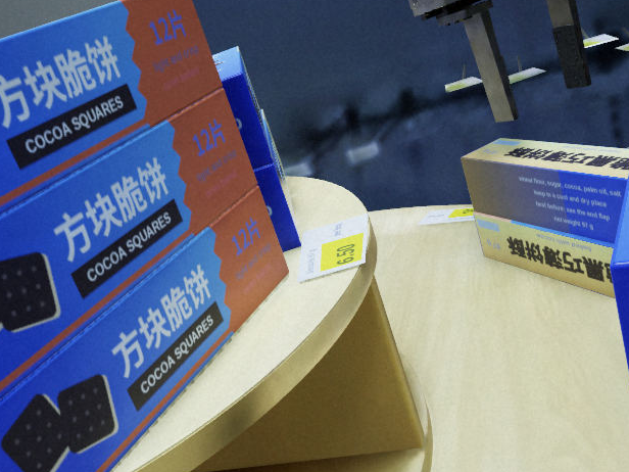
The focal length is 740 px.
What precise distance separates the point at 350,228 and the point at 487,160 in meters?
0.242

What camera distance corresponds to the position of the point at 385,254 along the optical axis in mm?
801

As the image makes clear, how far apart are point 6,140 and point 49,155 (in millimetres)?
19

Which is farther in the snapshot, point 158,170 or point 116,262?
point 158,170

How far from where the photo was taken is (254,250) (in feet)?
1.292

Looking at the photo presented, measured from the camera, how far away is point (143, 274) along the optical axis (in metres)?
0.317

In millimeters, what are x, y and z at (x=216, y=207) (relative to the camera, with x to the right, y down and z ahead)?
(-49, -14, 369)

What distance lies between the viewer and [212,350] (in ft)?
1.156

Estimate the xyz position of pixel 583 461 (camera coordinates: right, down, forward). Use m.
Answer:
(0.155, 0.130, 0.428)

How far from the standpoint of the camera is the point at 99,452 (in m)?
0.282

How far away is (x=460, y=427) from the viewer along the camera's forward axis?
49.0 cm

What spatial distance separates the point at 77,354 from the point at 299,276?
0.158 metres

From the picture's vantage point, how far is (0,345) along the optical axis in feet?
0.819

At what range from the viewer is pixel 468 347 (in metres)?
0.578

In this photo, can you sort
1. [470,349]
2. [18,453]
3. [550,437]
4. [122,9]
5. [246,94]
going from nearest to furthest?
[18,453]
[122,9]
[246,94]
[550,437]
[470,349]

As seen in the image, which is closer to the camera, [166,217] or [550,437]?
[166,217]

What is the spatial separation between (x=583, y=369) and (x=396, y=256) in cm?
30.2
